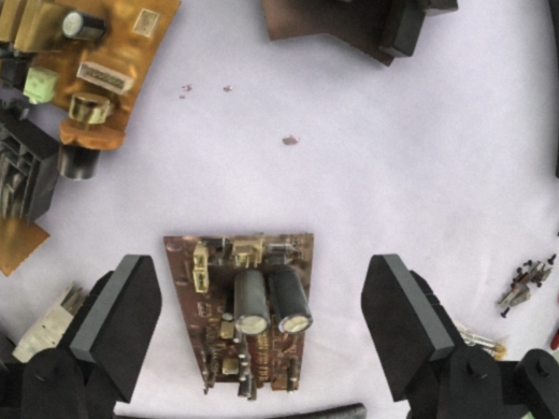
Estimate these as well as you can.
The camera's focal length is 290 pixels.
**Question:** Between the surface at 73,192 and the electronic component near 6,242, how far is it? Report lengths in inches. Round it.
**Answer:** 2 inches

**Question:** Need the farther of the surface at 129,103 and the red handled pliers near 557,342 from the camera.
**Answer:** the red handled pliers near 557,342

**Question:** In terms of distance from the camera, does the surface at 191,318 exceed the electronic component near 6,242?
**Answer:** yes

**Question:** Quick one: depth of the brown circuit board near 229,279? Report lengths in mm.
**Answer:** 152 millimetres

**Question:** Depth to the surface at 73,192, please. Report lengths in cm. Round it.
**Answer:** 13 centimetres

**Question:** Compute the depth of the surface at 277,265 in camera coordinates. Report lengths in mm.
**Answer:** 150 millimetres

